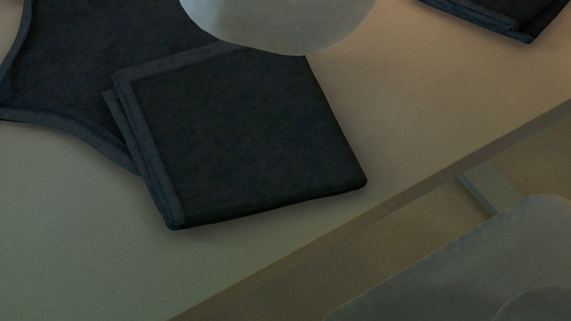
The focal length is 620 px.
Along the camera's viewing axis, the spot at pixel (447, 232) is 49.5 inches out.
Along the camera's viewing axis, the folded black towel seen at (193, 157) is 18.3 inches out.
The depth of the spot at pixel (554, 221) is 37.1 inches.
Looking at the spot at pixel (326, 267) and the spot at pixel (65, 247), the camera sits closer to the spot at pixel (65, 247).
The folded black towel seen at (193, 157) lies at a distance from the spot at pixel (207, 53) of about 3.8 inches.
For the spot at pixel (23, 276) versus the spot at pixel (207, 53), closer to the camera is the spot at pixel (23, 276).
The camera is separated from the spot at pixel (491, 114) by 19.4 inches.
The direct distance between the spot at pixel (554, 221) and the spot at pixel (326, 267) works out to 17.6 inches.
